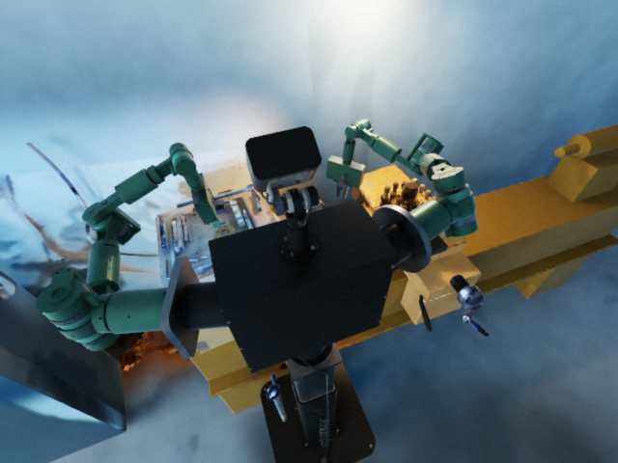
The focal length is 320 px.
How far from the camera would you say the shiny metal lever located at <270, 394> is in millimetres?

1074 mm

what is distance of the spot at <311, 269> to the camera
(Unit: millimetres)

556 mm

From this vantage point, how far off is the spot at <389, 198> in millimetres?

1331 mm

